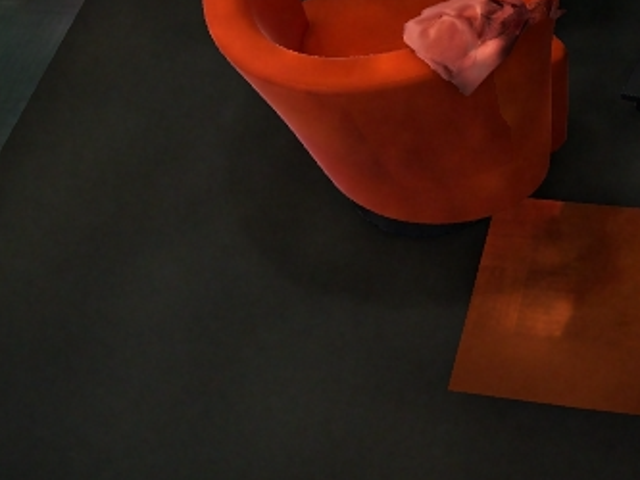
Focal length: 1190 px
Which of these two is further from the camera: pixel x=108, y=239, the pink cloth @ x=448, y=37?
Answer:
pixel x=108, y=239
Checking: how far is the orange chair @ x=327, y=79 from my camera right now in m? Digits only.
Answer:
2.65
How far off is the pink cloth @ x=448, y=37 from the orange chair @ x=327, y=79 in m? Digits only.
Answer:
0.29
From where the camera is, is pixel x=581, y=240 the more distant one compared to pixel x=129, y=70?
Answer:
no
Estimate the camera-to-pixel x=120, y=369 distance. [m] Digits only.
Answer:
3.31
